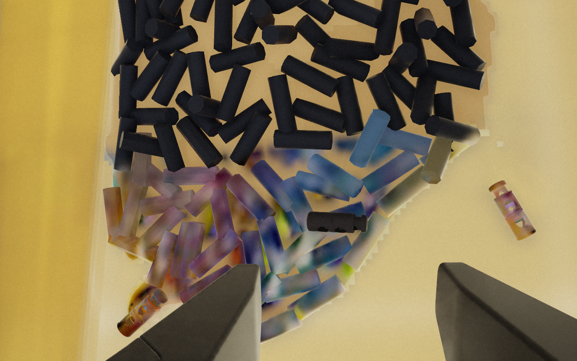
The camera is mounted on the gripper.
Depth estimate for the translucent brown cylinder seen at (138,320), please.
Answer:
0.264 metres
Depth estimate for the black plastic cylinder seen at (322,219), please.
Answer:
0.248 metres
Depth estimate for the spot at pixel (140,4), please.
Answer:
0.275 metres
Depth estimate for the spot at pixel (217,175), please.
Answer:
0.267 metres
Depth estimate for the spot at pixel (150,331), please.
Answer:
0.079 metres
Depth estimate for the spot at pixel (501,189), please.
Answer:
0.243 metres
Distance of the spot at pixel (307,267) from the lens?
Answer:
0.253 metres
